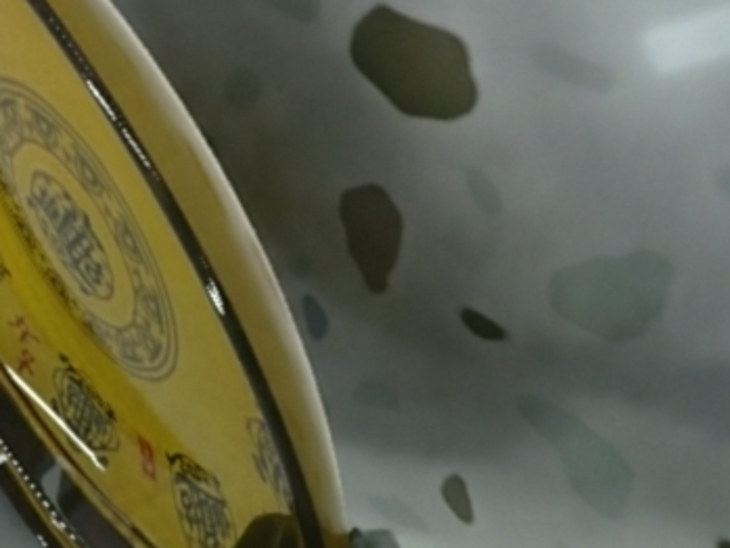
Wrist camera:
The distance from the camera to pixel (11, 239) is 0.176m.
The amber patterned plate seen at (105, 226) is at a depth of 0.136m.
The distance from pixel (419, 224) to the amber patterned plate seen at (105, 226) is 0.046m.
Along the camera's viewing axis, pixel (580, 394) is 0.131m out.
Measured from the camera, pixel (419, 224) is 0.135m away.
